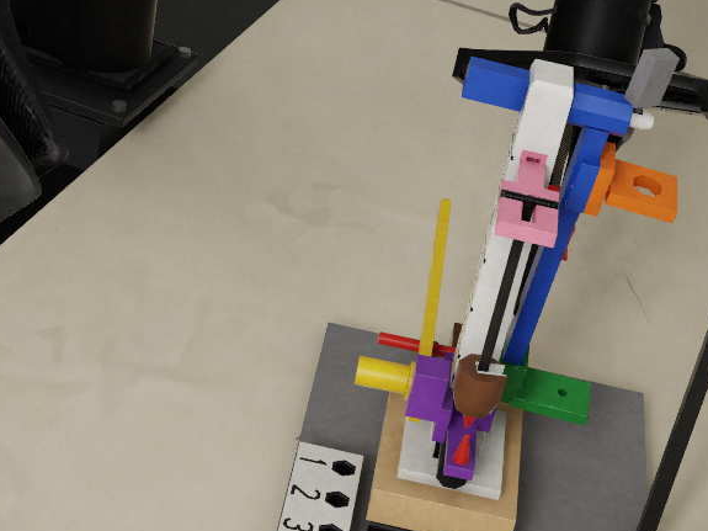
dist the orange plate at (665, 187) to the bob at (473, 387) - 13.2cm.
the orange plate at (665, 187) depth (from camera) - 83.4cm.
depth order the surface at (152, 309) vs the blue block at (485, 84) - farther - The surface at (152, 309).
the grey block at (661, 60) or the surface at (608, 279) nearer camera - The grey block at (661, 60).
